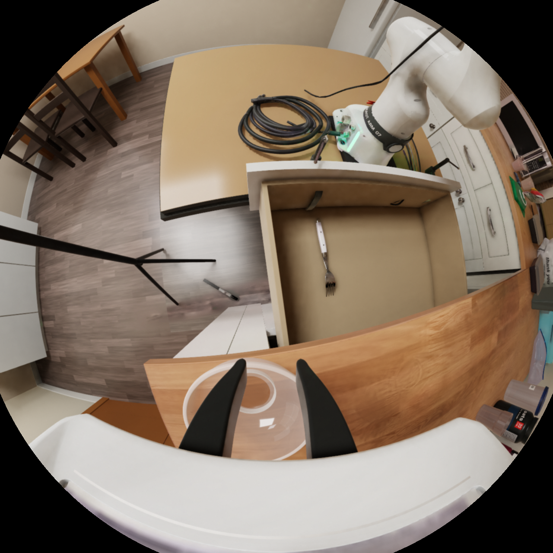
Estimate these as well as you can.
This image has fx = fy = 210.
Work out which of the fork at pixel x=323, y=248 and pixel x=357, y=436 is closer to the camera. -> It's pixel x=357, y=436.
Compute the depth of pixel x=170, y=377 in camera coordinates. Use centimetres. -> Roughly 26.5 cm from the viewpoint.
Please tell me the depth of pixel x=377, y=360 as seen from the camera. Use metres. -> It's roughly 0.301 m from the lens.
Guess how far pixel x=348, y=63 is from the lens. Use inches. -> Maybe 18.7 in.
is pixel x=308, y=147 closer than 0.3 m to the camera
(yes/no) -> No
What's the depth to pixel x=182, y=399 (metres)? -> Estimated at 0.265 m.
